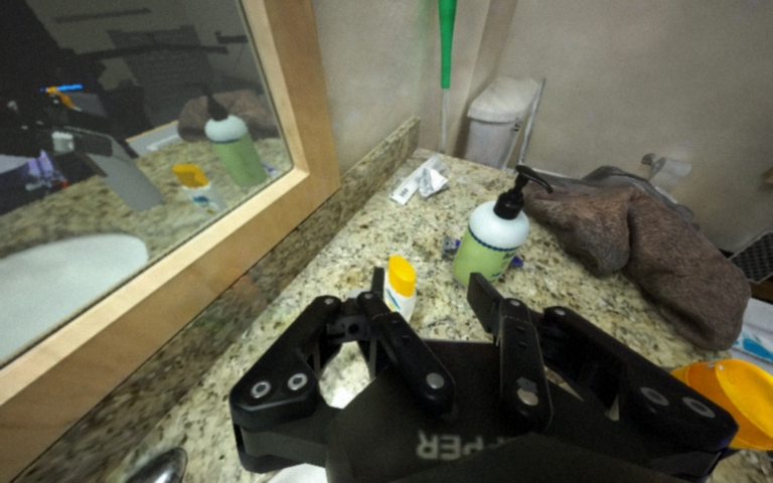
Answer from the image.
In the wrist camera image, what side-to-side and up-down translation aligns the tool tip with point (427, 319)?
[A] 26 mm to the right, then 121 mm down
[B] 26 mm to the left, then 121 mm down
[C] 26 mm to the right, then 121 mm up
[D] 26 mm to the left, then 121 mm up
A
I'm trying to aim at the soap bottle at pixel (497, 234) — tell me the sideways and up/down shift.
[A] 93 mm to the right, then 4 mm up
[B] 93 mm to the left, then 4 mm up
A
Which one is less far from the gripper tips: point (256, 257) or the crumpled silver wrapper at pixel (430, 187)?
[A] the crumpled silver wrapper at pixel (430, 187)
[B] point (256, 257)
B
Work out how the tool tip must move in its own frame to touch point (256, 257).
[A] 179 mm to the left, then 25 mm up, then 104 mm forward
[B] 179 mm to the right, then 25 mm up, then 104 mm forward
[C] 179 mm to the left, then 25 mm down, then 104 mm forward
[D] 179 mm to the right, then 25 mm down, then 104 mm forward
C
